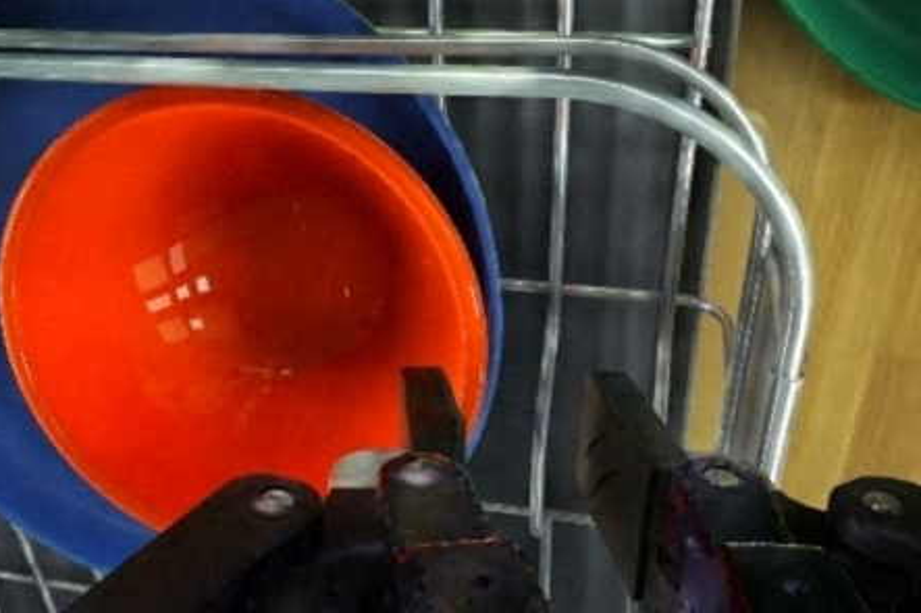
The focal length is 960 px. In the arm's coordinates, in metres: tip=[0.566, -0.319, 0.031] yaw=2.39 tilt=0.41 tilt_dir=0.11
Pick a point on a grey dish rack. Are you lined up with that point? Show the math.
Grey dish rack: pixel (772, 383)
Going straight down, the gripper lands at: (563, 172)
Error right in the picture ≈ 0.047 m
Error up in the picture ≈ -0.002 m
Picture right, in the arm's axes = (cos(yaw), sin(yaw)) = (cos(2.39), sin(2.39)) = (-0.731, 0.683)
Picture up, in the arm's axes = (-sin(yaw), cos(yaw)) = (-0.683, -0.731)
Move = error right * picture right + error up * picture up = 0.047 * (-0.731, 0.683) + (-0.002) * (-0.683, -0.731) = (-0.033, 0.034) m
Goal = tip + move = (0.566, -0.319) + (-0.033, 0.034) = (0.533, -0.285) m
Distance to move = sqrt((-0.033)^2 + 0.034^2) = 0.047 m
Lined up (within 0.02 m)? 0.047 >= 0.02, so no
